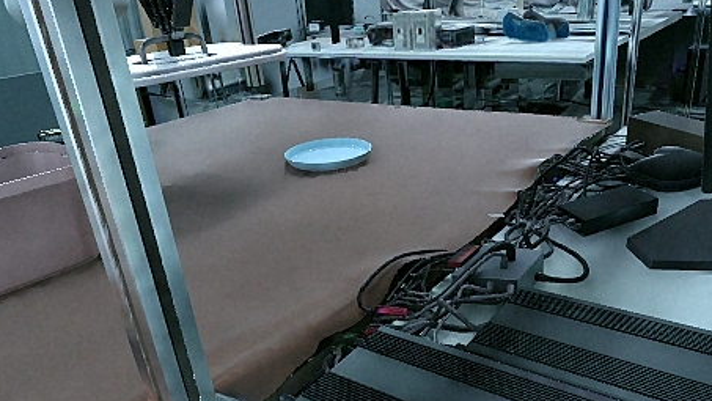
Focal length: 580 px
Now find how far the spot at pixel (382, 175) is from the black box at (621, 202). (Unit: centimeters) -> 44.6cm.
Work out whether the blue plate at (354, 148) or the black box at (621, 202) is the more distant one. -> The blue plate.
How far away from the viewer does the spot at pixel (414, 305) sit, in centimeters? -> 66.5cm.
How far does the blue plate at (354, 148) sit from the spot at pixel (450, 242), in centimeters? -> 53.8cm.
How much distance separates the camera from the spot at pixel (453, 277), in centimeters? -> 67.4cm.
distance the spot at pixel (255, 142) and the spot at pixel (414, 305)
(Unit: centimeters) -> 89.0cm.
